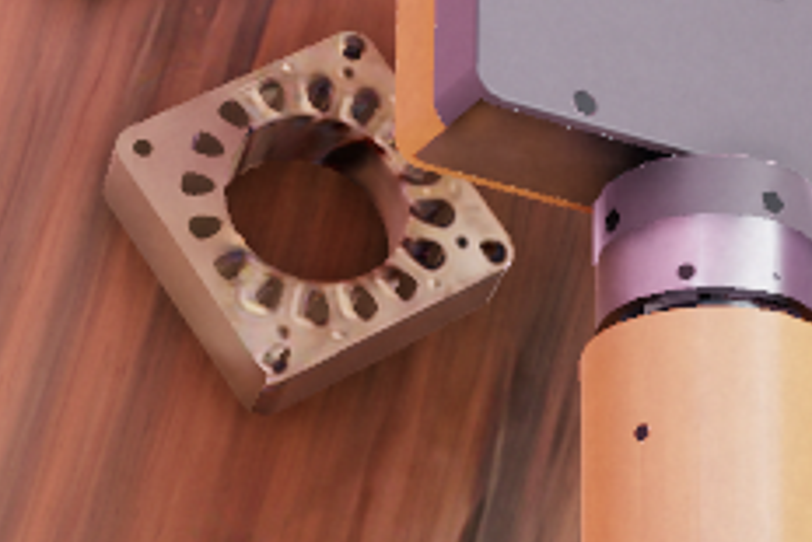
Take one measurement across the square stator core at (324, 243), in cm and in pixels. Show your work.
Physical span ~ 7.8 cm
Edges: (220, 88), (395, 349)
Span in pixels = sqrt((395 - 220)**2 + (349 - 88)**2) = 314 px
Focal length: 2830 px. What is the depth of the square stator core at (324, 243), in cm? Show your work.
Depth = focal length * physical span / span in pixels = 2830 * 7.8 / 314 = 70.3 cm
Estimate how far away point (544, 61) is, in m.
0.536
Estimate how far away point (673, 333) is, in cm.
52.9
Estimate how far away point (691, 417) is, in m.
0.521
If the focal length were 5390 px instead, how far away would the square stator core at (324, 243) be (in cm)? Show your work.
Depth = focal length * physical span / span in pixels = 5390 * 7.8 / 314 = 133.9 cm
